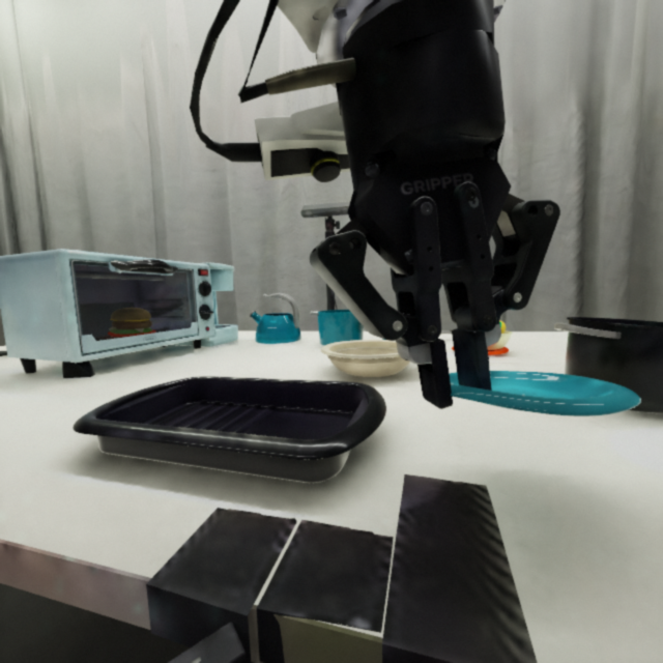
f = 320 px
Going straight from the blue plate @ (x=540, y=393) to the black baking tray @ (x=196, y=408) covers 12.7 inches.
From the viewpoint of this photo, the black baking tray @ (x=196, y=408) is 13.8 inches away.
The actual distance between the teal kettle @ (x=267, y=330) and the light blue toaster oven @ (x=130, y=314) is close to 12.3 inches.
